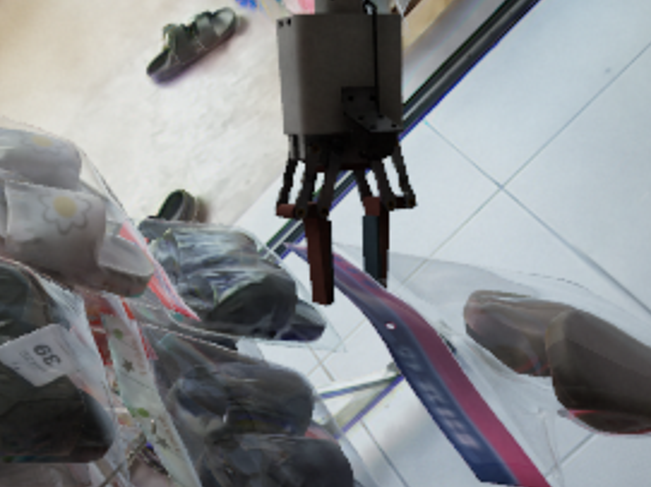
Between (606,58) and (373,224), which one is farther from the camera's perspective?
(606,58)

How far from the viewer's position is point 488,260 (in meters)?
1.502

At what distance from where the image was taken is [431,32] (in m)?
1.810

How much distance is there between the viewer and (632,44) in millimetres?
1542

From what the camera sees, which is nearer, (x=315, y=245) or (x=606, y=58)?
(x=315, y=245)

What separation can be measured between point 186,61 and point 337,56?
1693 mm

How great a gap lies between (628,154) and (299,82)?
2.996 feet

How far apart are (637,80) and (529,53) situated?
207 millimetres

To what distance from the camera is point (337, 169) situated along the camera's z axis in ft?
2.233

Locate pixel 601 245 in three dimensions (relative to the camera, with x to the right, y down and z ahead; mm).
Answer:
(387, 4, 1407)

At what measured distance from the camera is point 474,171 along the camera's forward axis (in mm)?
1599

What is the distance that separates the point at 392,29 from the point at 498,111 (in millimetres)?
974

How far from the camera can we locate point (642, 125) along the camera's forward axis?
4.800 feet

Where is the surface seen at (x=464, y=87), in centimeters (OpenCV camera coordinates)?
(23.7, -26.8, 169.8)

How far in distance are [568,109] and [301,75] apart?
980 mm

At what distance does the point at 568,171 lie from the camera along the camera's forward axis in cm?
149.8

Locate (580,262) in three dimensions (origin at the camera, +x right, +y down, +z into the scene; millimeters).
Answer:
(359, 27, 1413)

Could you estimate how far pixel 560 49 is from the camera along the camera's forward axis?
1618 millimetres

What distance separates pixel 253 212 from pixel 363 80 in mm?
1189

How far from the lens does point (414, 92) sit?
5.780ft
